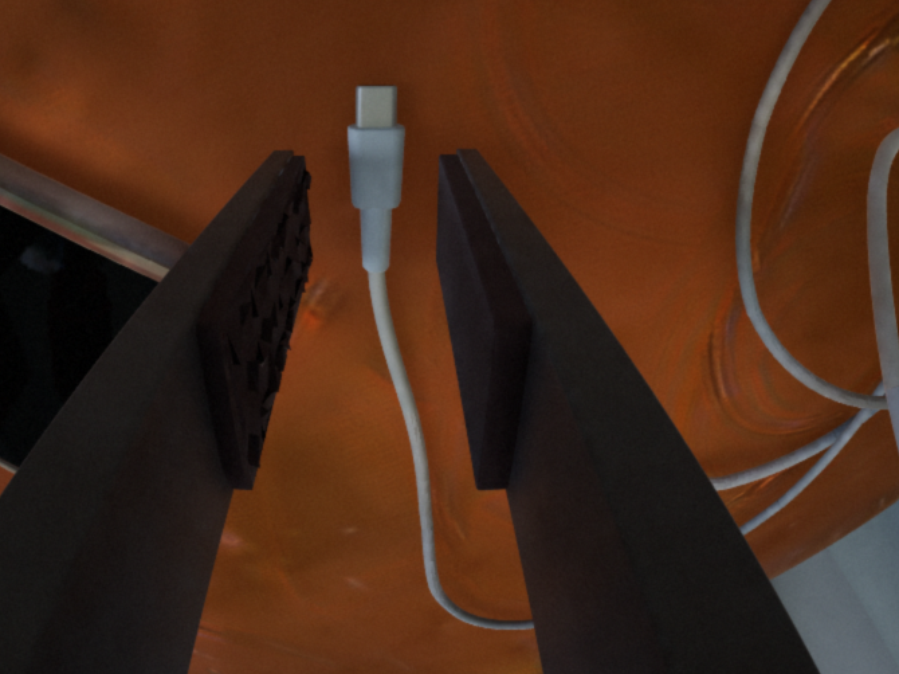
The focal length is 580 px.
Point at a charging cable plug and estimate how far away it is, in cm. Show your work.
Position in the image: (365, 164)
Edge pixels: (376, 84), (376, 272)
Apparent size = 272 − 84 = 188 px
Real size ≈ 3.4 cm
Depth = focal length × real size ÷ apparent size = 580 × 3.4 ÷ 188 = 10.5 cm
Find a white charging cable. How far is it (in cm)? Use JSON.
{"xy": [898, 390], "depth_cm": 6.5}
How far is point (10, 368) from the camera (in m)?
0.106
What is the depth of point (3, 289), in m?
0.098
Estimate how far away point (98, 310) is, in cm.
10.0
